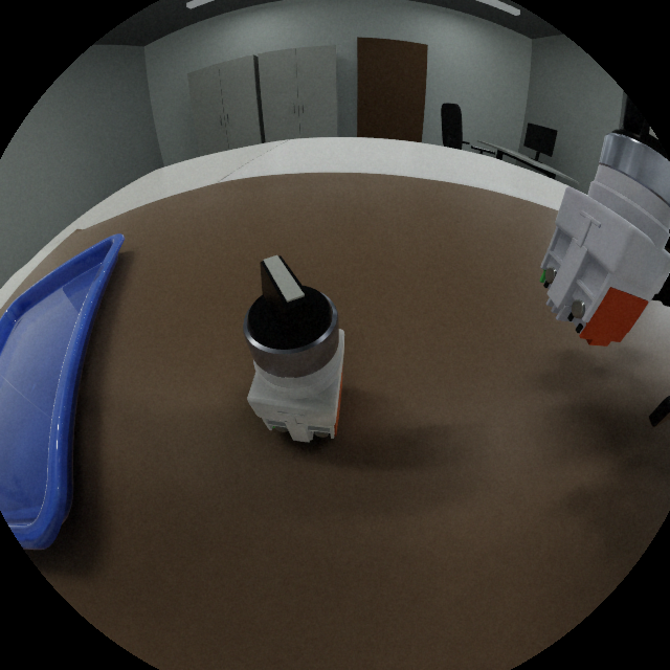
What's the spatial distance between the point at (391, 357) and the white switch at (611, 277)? 4.3 in
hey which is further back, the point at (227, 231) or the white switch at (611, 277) the point at (227, 231)
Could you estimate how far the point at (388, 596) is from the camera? 2.4 in
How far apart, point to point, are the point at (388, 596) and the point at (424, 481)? 2.0 in
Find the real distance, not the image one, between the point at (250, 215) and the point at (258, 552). 12.2 in
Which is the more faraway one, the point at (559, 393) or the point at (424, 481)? the point at (559, 393)
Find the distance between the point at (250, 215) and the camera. 10.8 in
